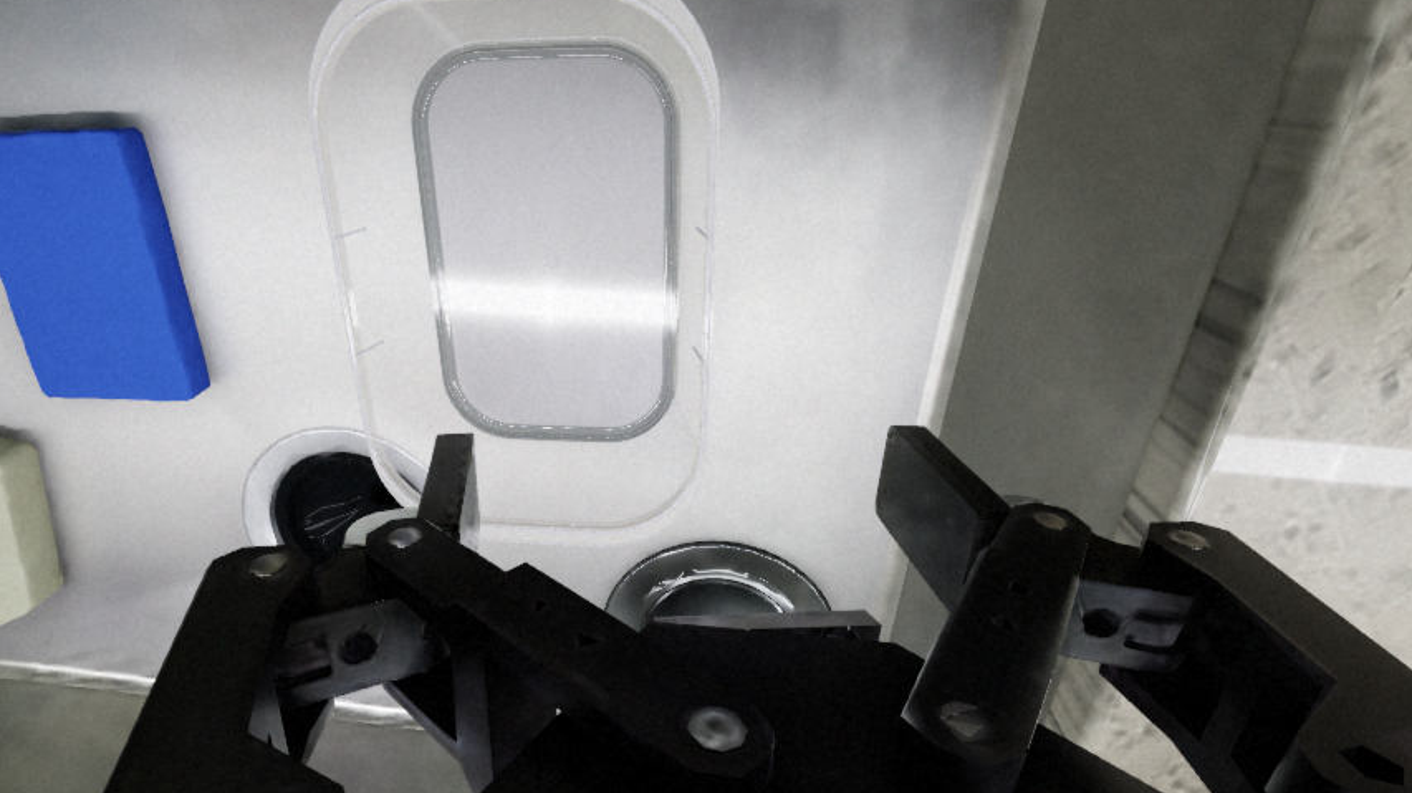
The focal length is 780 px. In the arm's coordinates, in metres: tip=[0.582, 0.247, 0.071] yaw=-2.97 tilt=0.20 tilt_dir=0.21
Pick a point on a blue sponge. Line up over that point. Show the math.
Blue sponge: pixel (126, 287)
Where the gripper would land: (686, 296)
Offset right in the picture ≈ -0.234 m
Offset up in the picture ≈ -0.009 m
Picture right, in the arm's axes = (cos(yaw), sin(yaw)) = (cos(-2.97), sin(-2.97)) = (-0.985, -0.171)
Picture up, in the arm's axes = (-sin(yaw), cos(yaw)) = (0.171, -0.985)
Move = offset right × picture right + offset up × picture up = -0.234 × (-0.985, -0.171) + (-0.009) × (0.171, -0.985) = (0.229, 0.049) m
Target = tip + move = (0.582, 0.247) + (0.229, 0.049) = (0.811, 0.296) m
Distance to move = √(0.229² + 0.049²) = 0.234 m
Lined up before the move (within 0.02 m)? 0.234 ≥ 0.02, so no
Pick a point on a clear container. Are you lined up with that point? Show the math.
Clear container: pixel (472, 255)
Where the gripper would land: (686, 296)
Offset right in the picture ≈ -0.087 m
Offset up in the picture ≈ 0.007 m
Picture right, in the arm's axes = (cos(yaw), sin(yaw)) = (cos(-2.97), sin(-2.97)) = (-0.985, -0.171)
Picture up, in the arm's axes = (-sin(yaw), cos(yaw)) = (0.171, -0.985)
Move = offset right × picture right + offset up × picture up = -0.087 × (-0.985, -0.171) + 0.007 × (0.171, -0.985) = (0.087, 0.008) m
Target = tip + move = (0.582, 0.247) + (0.087, 0.008) = (0.669, 0.255) m
Distance to move = √(0.087² + 0.008²) = 0.087 m
Lined up (within 0.02 m)? 0.087 ≥ 0.02, so no
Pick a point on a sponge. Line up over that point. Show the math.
Sponge: pixel (2, 542)
Where the gripper would land: (686, 296)
Offset right in the picture ≈ -0.330 m
Offset up in the picture ≈ -0.140 m
Picture right, in the arm's axes = (cos(yaw), sin(yaw)) = (cos(-2.97), sin(-2.97)) = (-0.985, -0.171)
Picture up, in the arm's axes = (-sin(yaw), cos(yaw)) = (0.171, -0.985)
Move = offset right × picture right + offset up × picture up = -0.330 × (-0.985, -0.171) + (-0.140) × (0.171, -0.985) = (0.301, 0.194) m
Target = tip + move = (0.582, 0.247) + (0.301, 0.194) = (0.883, 0.441) m
Distance to move = √(0.301² + 0.194²) = 0.358 m
Lined up before the move (within 0.02 m)? 0.358 ≥ 0.02, so no
